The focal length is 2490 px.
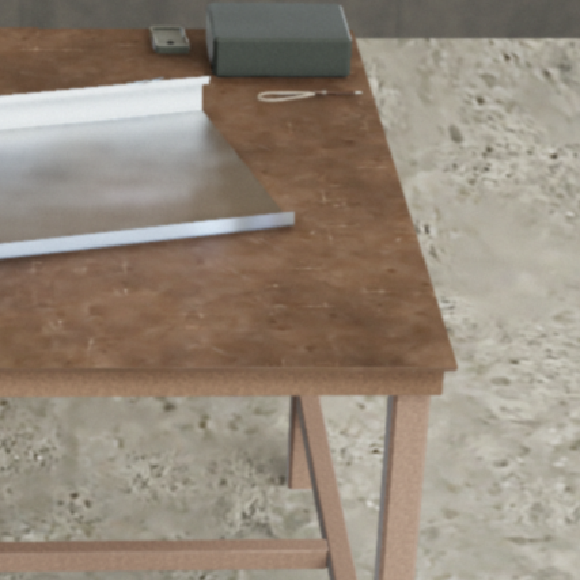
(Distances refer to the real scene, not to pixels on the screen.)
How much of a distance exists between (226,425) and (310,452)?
39.8 cm

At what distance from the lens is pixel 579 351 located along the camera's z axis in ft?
13.294

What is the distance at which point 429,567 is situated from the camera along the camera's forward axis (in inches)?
137.93

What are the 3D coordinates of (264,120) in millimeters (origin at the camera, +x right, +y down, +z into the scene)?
(-32, -212, 3103)

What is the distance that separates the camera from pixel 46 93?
3.005 meters

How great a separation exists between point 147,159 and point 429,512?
885 mm

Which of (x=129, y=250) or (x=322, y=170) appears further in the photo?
(x=322, y=170)

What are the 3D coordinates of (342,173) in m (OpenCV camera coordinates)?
(0.063, -0.140, 2.975)

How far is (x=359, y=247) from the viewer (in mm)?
2801

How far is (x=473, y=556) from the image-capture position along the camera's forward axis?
3530mm

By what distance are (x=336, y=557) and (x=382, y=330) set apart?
641mm

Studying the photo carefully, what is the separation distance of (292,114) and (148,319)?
576 mm

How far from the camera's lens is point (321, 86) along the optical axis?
3.207m

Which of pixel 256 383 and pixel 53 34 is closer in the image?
pixel 256 383

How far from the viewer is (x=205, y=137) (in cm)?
304.1

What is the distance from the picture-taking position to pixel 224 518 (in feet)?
11.765

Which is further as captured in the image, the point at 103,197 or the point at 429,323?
the point at 103,197
